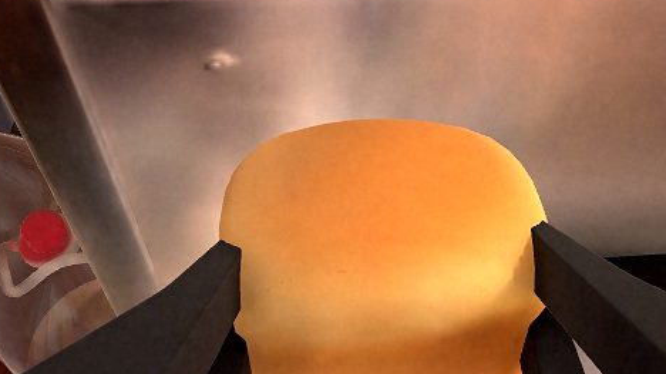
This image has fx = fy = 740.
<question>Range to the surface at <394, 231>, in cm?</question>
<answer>11.3</answer>
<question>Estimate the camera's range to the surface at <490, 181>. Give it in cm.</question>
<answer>12.2</answer>
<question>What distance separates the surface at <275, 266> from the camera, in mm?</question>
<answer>113</answer>
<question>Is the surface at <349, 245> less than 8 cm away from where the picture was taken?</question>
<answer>no</answer>
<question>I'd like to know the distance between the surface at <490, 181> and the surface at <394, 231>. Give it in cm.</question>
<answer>2.1</answer>
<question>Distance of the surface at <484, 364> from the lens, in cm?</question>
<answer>12.4</answer>
